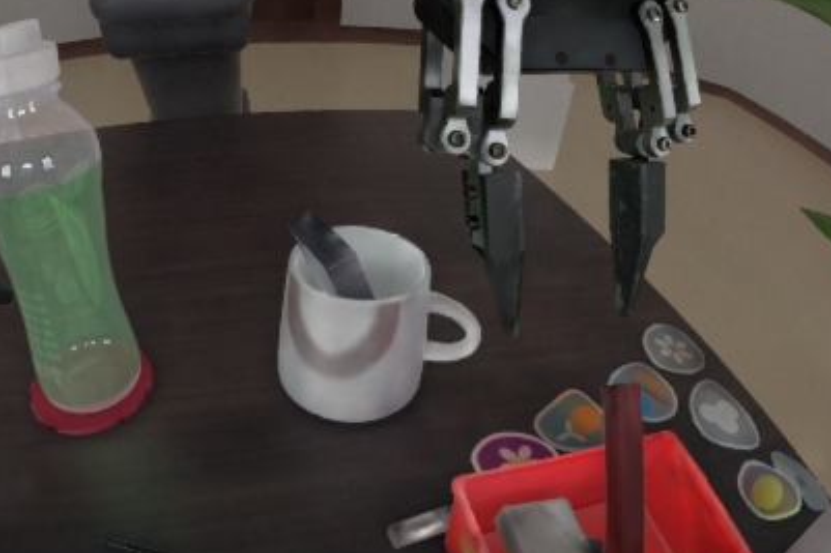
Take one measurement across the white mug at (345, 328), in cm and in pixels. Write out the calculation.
Real size ≈ 11.9 cm
Endpoints: (279, 380), (428, 264)
Size in the image = √((428 - 279)² + (380 - 264)²) = 189 px
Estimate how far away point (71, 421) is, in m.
0.322
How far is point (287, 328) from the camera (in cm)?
33.3
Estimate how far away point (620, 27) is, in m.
0.145
